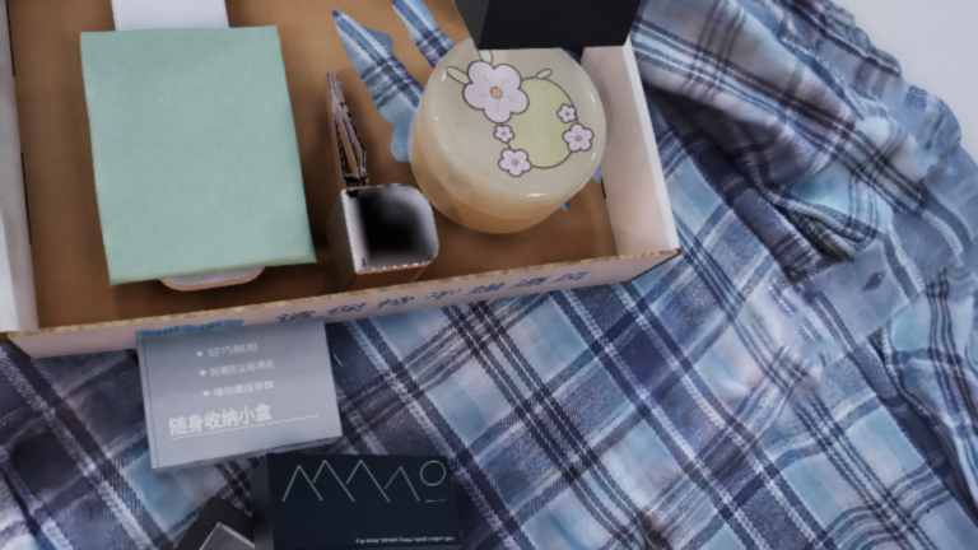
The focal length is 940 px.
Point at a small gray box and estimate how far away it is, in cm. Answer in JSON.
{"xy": [241, 374], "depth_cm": 33.2}
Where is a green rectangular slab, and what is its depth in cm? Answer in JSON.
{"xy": [192, 213], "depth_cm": 33.8}
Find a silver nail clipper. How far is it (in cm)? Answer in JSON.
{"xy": [335, 94], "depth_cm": 38.0}
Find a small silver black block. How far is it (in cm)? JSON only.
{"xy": [369, 257], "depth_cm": 33.1}
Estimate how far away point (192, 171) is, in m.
0.34
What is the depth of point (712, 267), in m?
0.42
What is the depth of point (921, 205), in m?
0.47
